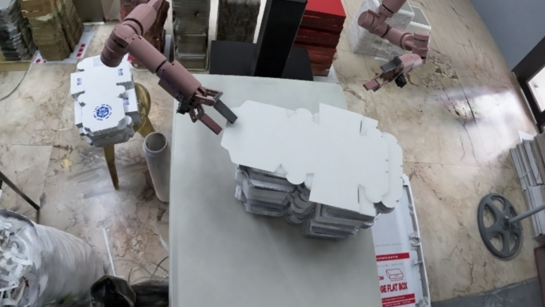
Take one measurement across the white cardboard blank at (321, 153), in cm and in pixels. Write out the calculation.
Actual span ~ 39.6 cm
Edges: (224, 127), (388, 171)
Span in the image = sqrt((388 - 224)**2 + (171 - 127)**2) = 170 px
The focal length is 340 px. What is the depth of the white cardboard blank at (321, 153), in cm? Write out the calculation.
Depth = focal length * actual span / span in the image = 340 * 39.6 / 170 = 79.2 cm
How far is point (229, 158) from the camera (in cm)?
102.9
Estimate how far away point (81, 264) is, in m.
1.206
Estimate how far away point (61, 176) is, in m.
1.666
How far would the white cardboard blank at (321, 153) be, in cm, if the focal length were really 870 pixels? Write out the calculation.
Depth = focal length * actual span / span in the image = 870 * 39.6 / 170 = 202.7 cm
